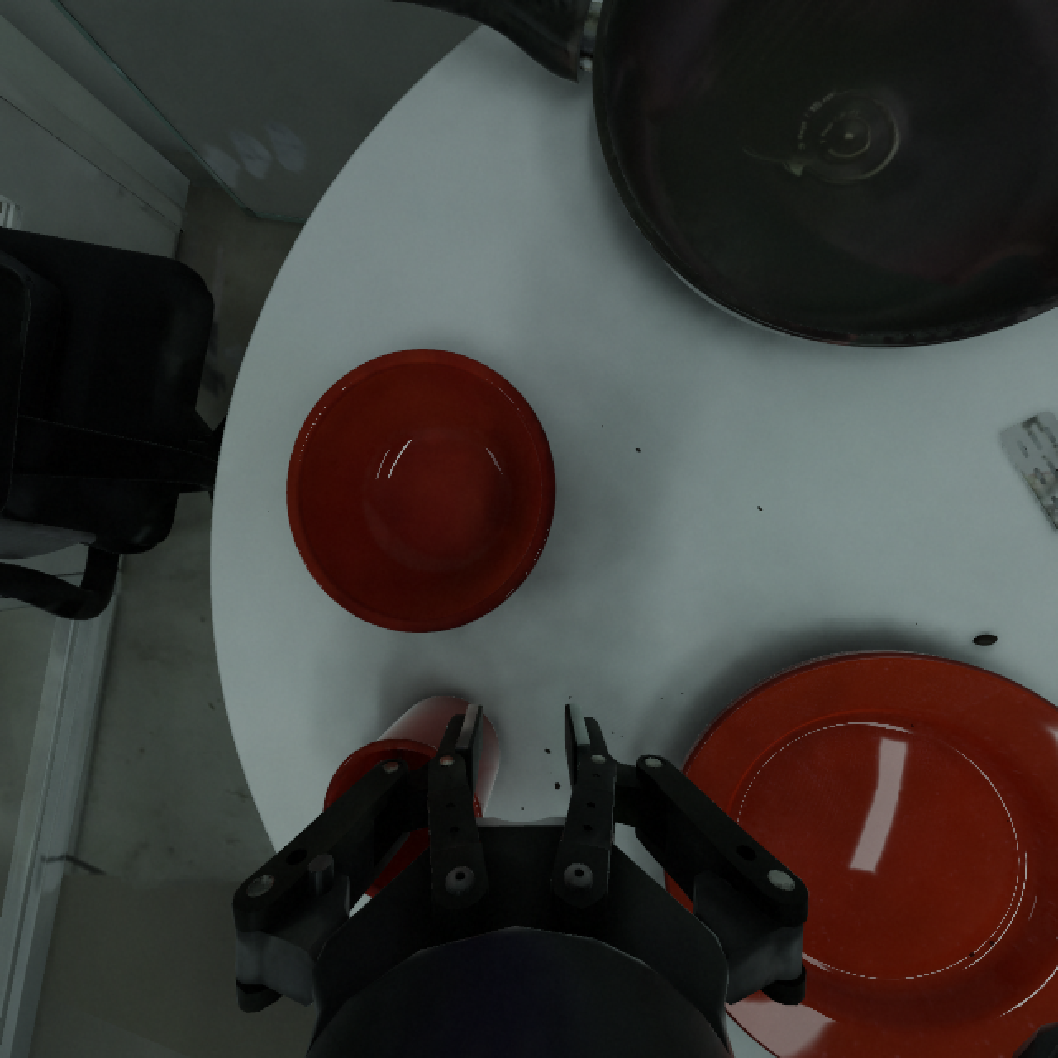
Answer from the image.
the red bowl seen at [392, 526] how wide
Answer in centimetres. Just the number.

16.4

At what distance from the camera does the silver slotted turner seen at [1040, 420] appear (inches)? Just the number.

10.4

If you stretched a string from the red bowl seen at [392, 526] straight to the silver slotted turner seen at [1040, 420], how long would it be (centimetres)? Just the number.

41.7

